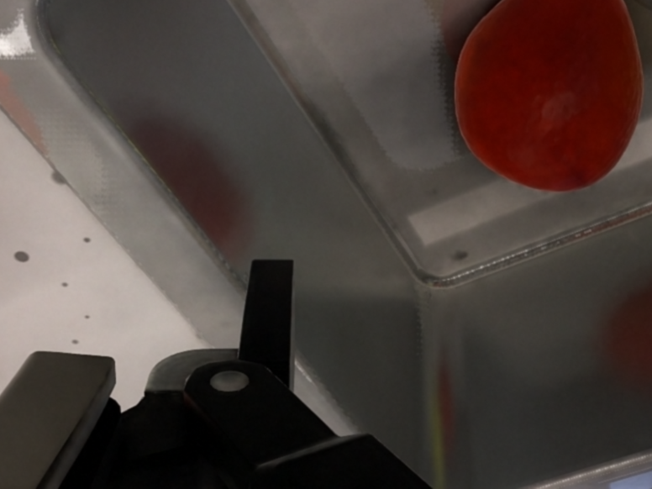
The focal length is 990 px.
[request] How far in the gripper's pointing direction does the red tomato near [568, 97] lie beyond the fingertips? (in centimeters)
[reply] 4.2 centimeters
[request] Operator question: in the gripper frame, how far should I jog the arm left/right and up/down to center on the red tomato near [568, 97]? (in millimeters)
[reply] Right by 22 millimeters and up by 22 millimeters
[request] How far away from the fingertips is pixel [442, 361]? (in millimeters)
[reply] 99 millimeters
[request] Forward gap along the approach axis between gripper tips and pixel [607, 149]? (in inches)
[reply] 1.8 inches
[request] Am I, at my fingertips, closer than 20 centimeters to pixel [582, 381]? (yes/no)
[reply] Yes
